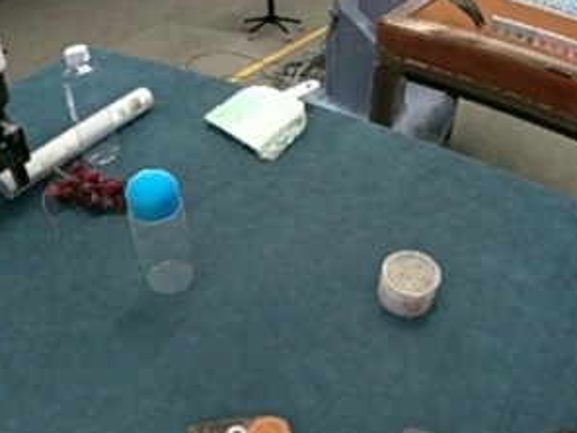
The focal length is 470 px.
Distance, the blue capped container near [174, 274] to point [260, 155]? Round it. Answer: 26 cm
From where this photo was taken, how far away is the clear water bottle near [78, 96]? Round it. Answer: 58 cm
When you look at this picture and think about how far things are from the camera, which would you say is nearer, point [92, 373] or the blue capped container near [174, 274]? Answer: point [92, 373]
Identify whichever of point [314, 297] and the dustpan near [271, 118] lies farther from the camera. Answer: the dustpan near [271, 118]
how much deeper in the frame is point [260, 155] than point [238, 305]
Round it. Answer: 19 cm
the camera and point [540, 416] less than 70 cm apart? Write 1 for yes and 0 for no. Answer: 1
